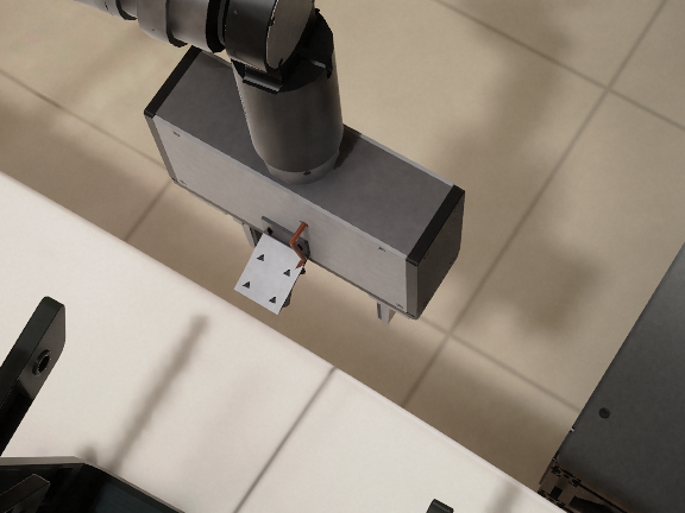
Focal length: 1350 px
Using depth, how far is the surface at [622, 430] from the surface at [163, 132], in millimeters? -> 656 mm
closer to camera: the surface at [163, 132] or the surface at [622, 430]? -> the surface at [163, 132]
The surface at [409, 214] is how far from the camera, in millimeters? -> 616 mm
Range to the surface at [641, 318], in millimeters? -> 1218 mm
